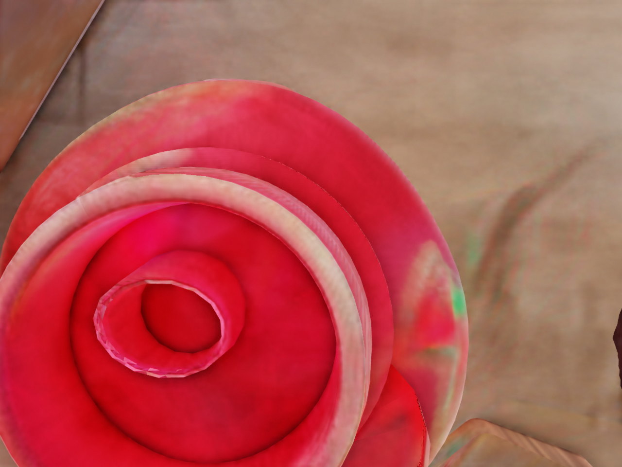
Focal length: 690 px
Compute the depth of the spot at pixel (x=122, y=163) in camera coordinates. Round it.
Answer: ~5 in
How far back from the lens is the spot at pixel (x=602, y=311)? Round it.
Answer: ~12 in
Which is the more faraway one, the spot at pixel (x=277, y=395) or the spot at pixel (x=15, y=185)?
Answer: the spot at pixel (x=15, y=185)
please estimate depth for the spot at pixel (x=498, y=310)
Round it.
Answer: ~12 in
